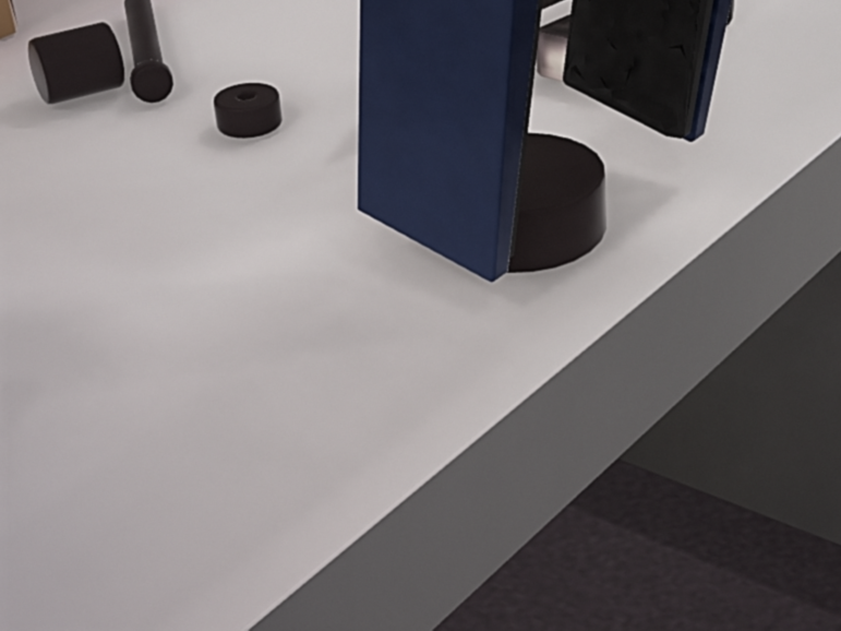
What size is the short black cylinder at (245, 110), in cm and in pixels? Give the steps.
Actual size ≈ 1.2 cm
Edges: (215, 114), (280, 106)
Size in pixels = √((280 − 215)² + (114 − 106)²) = 65 px
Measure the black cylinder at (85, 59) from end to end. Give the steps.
Actual size ≈ 1.8 cm
Edges: (31, 73), (120, 51)
Size in pixels = √((120 − 31)² + (73 − 51)²) = 92 px
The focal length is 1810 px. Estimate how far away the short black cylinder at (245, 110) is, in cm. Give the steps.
Distance from the camera = focal length × actual size ÷ size in pixels = 1810 × 1.2 ÷ 65 = 33.4 cm
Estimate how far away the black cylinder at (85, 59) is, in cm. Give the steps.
Distance from the camera = focal length × actual size ÷ size in pixels = 1810 × 1.8 ÷ 92 = 35.4 cm
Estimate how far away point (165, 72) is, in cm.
34.0
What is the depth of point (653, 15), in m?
0.293
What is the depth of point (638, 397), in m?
0.283
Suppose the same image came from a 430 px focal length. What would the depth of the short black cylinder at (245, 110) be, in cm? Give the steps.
Distance from the camera = focal length × actual size ÷ size in pixels = 430 × 1.2 ÷ 65 = 7.9 cm
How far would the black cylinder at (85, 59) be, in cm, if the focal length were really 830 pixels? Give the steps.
Distance from the camera = focal length × actual size ÷ size in pixels = 830 × 1.8 ÷ 92 = 16.2 cm
